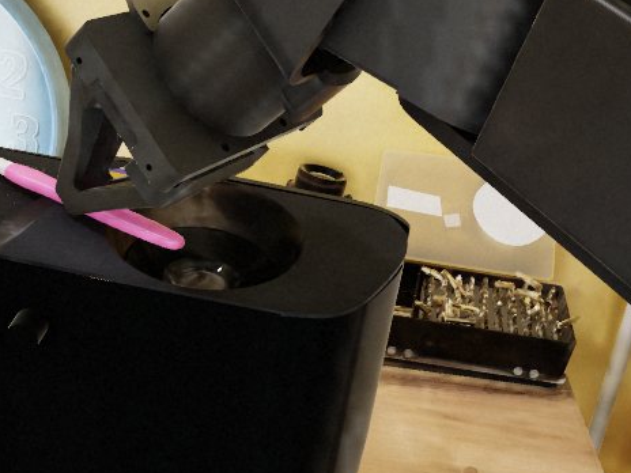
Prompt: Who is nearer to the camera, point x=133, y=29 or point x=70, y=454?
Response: point x=133, y=29

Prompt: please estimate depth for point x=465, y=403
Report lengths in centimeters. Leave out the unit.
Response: 78.0

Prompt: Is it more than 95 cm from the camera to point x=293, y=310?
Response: nope

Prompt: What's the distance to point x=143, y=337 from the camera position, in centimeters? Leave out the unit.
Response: 43.6

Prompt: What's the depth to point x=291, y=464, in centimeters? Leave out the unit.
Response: 46.2

